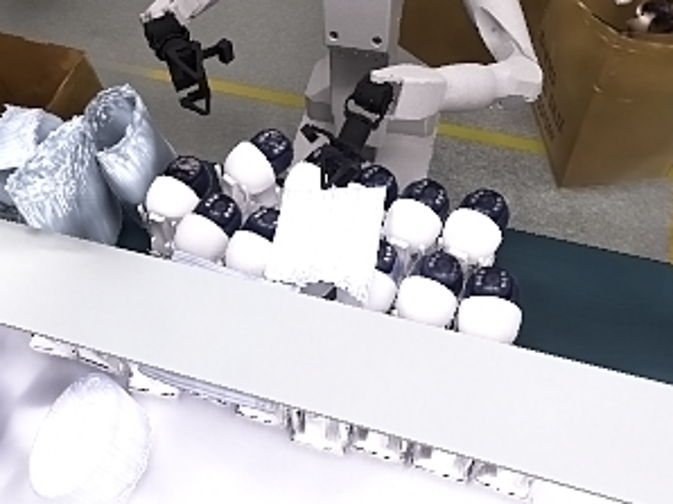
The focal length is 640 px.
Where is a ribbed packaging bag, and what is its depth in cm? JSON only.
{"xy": [306, 220], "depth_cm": 126.5}
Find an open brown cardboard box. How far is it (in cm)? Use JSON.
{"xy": [613, 77], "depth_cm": 199.5}
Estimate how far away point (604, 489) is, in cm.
75.7
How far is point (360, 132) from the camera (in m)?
1.282
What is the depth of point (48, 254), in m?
0.975
